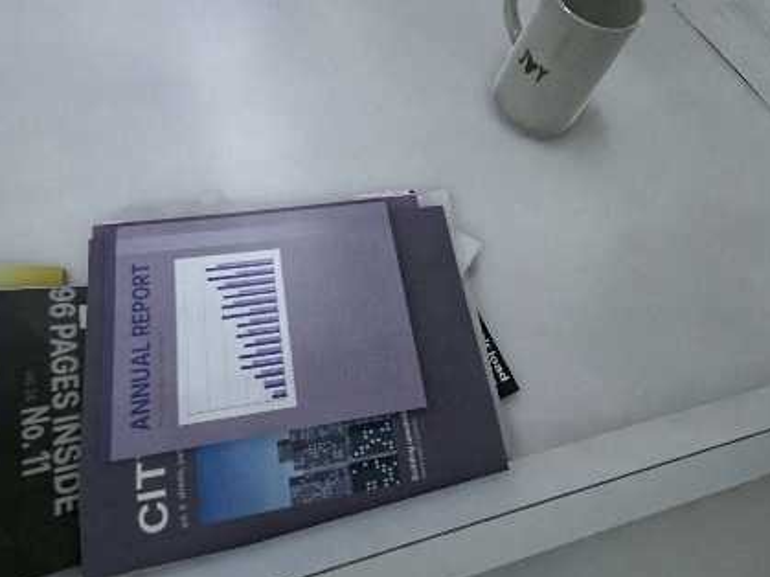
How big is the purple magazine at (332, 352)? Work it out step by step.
Physical size ≈ 29.4 cm
Opposite edges: (82, 408), (472, 322)
Size in the image = √((472 - 82)² + (408 - 322)²) = 399 px
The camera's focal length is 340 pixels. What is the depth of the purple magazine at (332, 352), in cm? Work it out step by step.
Distance = focal length · physical size / size in the image = 340 · 29.4 / 399 = 25.1 cm
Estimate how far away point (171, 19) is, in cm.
38.1
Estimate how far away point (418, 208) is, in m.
0.307
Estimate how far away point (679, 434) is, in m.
0.238
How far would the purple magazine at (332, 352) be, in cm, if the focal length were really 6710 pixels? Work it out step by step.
Distance = focal length · physical size / size in the image = 6710 · 29.4 / 399 = 494.4 cm
